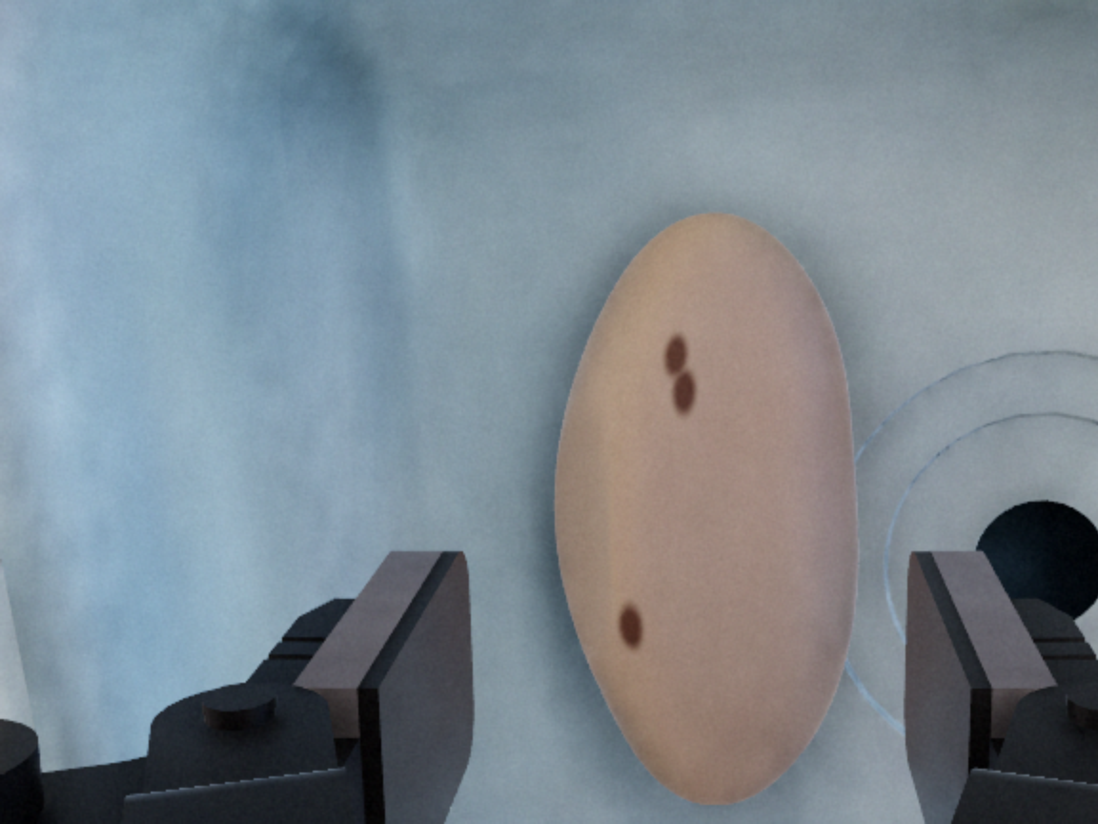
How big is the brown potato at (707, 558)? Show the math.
Physical size ~ 7.1 cm
Edges: (693, 215), (718, 804)
Size in the image = sqrt((718 - 693)**2 + (804 - 215)**2) = 590 px
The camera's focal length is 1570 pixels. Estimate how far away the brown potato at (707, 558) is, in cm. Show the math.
Distance = focal length * physical size / size in the image = 1570 * 7.1 / 590 = 18.9 cm
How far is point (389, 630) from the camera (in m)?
0.13
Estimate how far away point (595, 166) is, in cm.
20.0
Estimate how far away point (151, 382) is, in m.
0.17
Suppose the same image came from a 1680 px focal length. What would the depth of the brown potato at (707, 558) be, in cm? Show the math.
Distance = focal length * physical size / size in the image = 1680 * 7.1 / 590 = 20.2 cm
